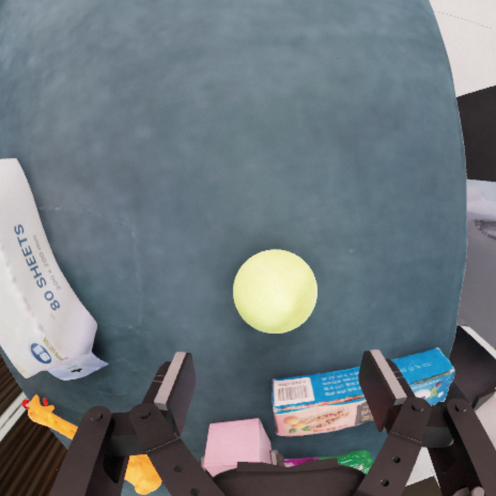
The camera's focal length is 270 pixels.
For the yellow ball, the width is 6.3 cm.
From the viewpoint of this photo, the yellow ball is 18.3 cm away.
